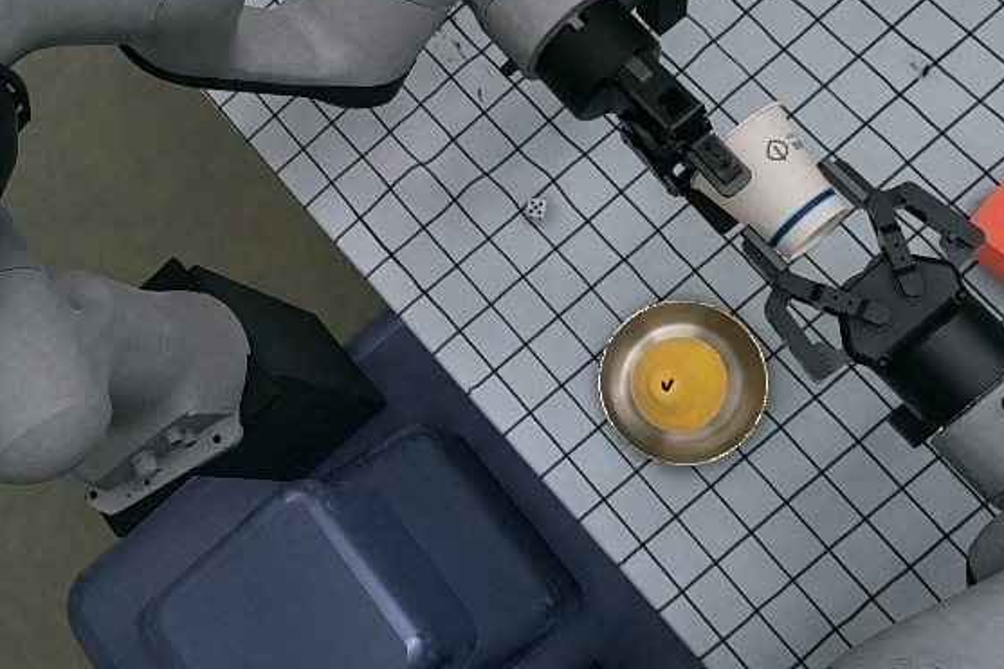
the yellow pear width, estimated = 7.4 cm
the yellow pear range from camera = 103.8 cm
